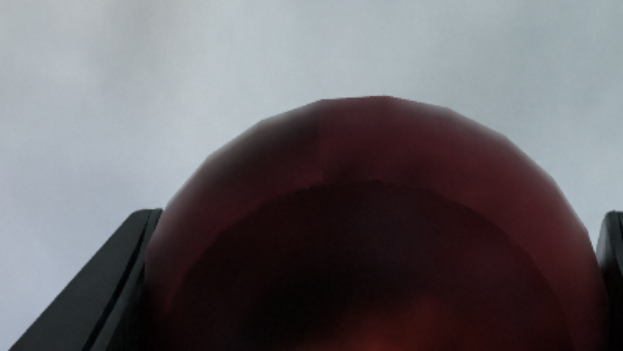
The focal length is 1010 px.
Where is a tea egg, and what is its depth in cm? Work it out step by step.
Pixel: (302, 290)
Endpoints: (138, 328), (608, 328)
Span in pixels = 608 - 138 = 470 px
Physical span ≈ 4.1 cm
Depth = focal length × physical span / span in pixels = 1010 × 4.1 / 470 = 8.8 cm
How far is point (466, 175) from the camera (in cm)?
8.7
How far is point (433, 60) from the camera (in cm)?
18.4
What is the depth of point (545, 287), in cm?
8.5
